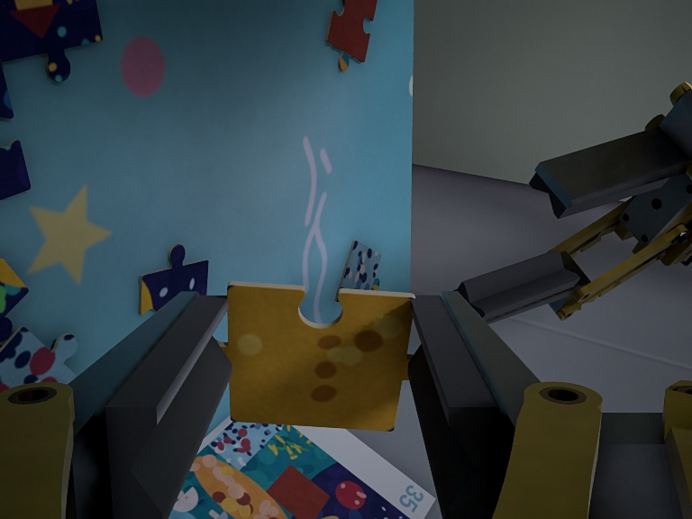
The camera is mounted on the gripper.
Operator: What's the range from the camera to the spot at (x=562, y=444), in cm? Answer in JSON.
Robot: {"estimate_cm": 8.0}
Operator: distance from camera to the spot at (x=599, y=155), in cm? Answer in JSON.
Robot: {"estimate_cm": 29.2}
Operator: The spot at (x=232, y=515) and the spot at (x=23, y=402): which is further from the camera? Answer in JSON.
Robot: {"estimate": "spot at (x=232, y=515)"}
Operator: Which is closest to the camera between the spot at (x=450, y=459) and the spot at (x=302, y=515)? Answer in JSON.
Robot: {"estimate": "spot at (x=450, y=459)"}
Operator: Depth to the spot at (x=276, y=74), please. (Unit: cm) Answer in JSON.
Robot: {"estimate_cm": 37.4}
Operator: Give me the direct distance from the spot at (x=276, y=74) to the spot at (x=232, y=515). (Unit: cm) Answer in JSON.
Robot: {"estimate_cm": 23.1}
